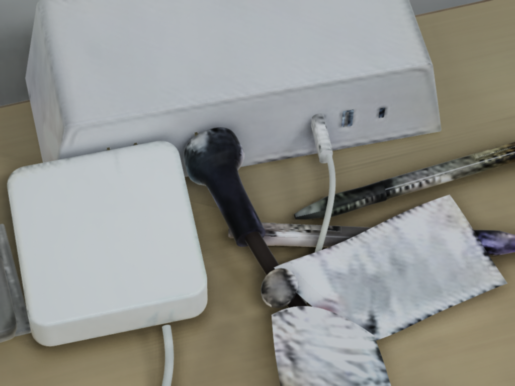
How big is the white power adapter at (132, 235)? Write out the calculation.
True span ≈ 7.9 cm
Edges: (18, 259), (195, 223)
Apparent span = √((195 - 18)² + (259 - 223)²) = 181 px
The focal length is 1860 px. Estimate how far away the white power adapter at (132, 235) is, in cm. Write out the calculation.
Distance = focal length · true span / apparent span = 1860 · 7.9 / 181 = 81.2 cm
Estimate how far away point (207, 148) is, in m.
0.840
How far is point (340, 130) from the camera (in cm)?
87.3
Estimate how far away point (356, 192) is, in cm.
86.0
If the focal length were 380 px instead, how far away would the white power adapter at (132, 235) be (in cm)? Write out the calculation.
Distance = focal length · true span / apparent span = 380 · 7.9 / 181 = 16.6 cm
